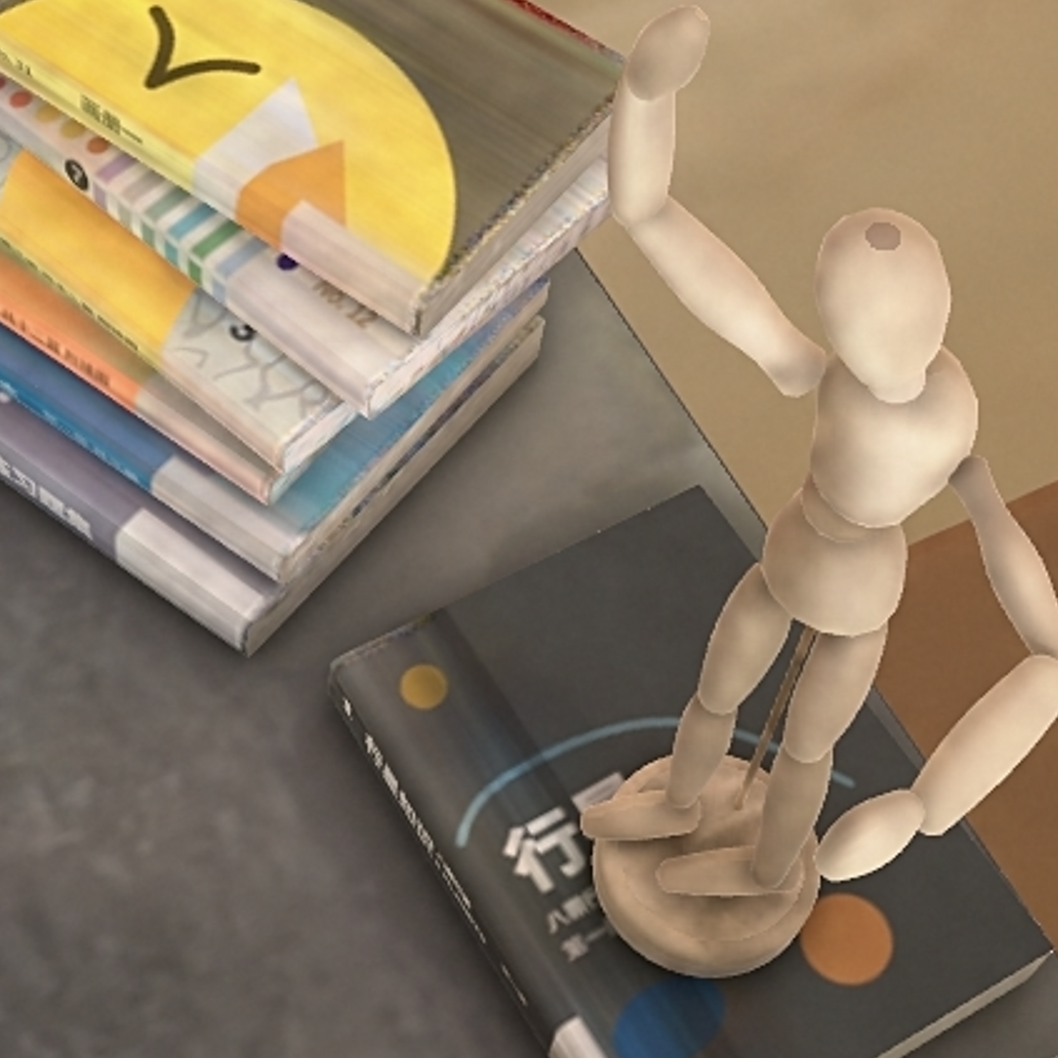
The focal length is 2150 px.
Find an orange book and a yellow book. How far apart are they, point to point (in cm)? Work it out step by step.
Orange book: at (56, 328), depth ≈ 78.2 cm
Yellow book: at (163, 308), depth ≈ 77.1 cm
Difference across the image ≈ 4.1 cm
Depth difference = 78.2 - 77.1 = 1.1 cm
Distance = √(difference across the image² + depth difference²) = √(4.1² + 1.1²) = 4.2 cm
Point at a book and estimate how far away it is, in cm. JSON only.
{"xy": [206, 581], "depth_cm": 77.0}
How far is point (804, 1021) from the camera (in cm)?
69.8
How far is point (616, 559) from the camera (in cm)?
78.7
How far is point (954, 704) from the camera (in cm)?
118.4
